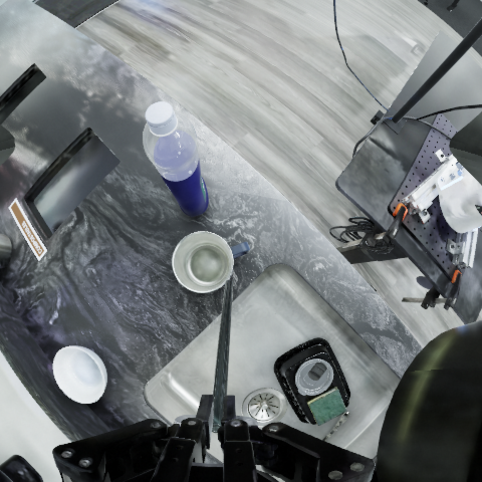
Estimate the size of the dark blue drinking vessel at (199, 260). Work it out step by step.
Actual size ≈ 9.4 cm
Endpoints: (172, 253), (232, 270)
Apparent size = √((232 − 172)² + (270 − 253)²) = 62 px
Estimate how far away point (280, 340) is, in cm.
60.0
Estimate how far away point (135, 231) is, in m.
0.49
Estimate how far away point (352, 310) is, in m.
0.47
